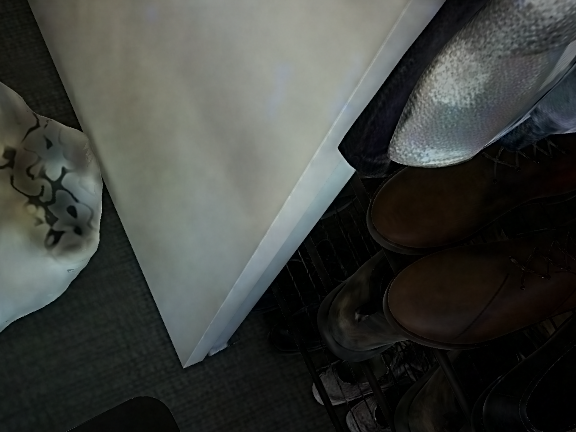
Estimate the depth separation of the shoe rack at pixel (313, 370) relative to the brown shoe at pixel (464, 289). Answer in cm. Tell me briefly.
Answer: About 42.8 cm.
Figure out the depth difference between the point at (502, 185) and the closer point at (142, 402)
Answer in cm. Tell me briefly.
Answer: 30.2 cm farther.
How long would a straight line from the brown shoe at pixel (464, 289) to the shoe rack at pixel (313, 370) be, in cm? Answer in a sentence.
Answer: It comes to 47.9 cm.
the point at (203, 349) vs the point at (480, 40), which is further away
Tell me briefly.
Answer: Probably the point at (203, 349).
Distance of the point at (396, 325) from the lens, in cm? Tell me briefly.
Answer: Estimated at 85.1 cm.
Range to the point at (333, 302), in cm? Answer in a sentence.
Answer: That's 104.3 cm.
How far does the camera sit from the point at (90, 185), in cm? Tell me briefly.
Answer: 134.6 cm, roughly.
